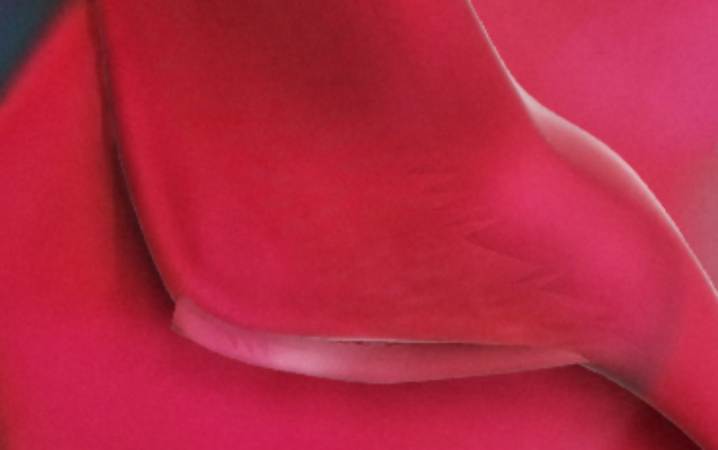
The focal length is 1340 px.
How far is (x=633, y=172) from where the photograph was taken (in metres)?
0.173

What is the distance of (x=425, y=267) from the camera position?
6.09 inches

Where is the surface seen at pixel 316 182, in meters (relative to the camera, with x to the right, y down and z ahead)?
(-0.005, -0.005, 0.153)

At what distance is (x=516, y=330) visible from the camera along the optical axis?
0.158m

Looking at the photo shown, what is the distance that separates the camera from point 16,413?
0.635 feet

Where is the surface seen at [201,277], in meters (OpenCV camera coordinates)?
(-0.020, 0.007, 0.167)

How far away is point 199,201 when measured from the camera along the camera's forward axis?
0.531ft

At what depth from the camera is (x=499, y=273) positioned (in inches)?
6.06

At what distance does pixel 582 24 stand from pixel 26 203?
0.248ft

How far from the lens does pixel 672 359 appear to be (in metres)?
0.159

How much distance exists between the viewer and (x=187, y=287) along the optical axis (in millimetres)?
169

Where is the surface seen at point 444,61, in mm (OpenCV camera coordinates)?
(9, -17, 142)

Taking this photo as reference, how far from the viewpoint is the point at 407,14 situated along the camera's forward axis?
0.140 meters
